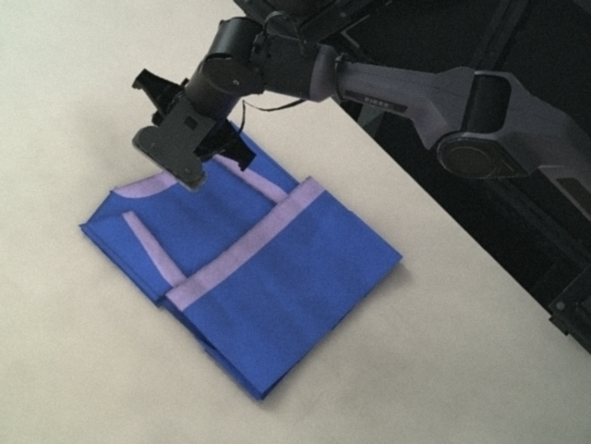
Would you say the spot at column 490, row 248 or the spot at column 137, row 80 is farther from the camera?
The spot at column 490, row 248 is the farther one.
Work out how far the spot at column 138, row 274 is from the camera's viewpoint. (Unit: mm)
1001 millimeters or so.
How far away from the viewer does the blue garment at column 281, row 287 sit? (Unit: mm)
Maybe 1022 millimeters.
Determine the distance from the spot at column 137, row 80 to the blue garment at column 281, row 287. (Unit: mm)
Roughly 295 millimeters.
